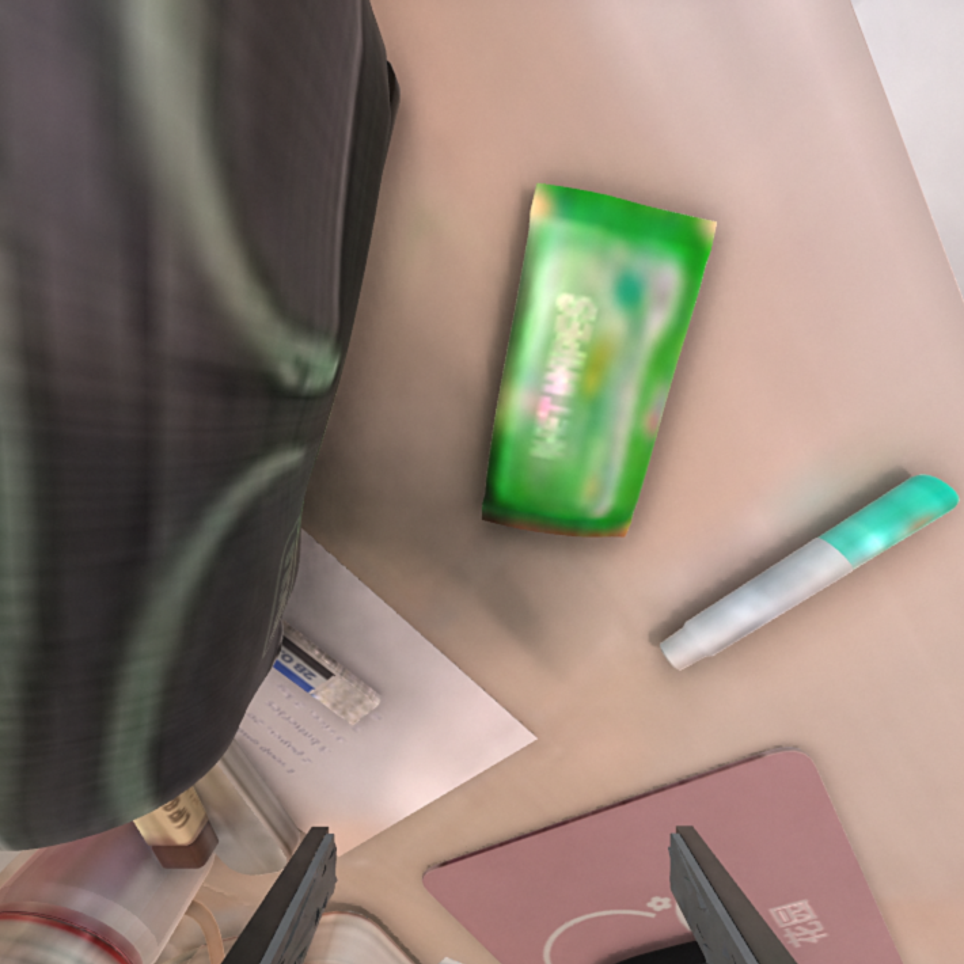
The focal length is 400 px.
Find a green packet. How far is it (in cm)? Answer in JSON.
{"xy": [606, 350], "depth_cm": 11.4}
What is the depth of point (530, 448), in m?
0.12
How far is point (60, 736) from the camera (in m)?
0.08
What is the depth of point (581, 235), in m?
0.11
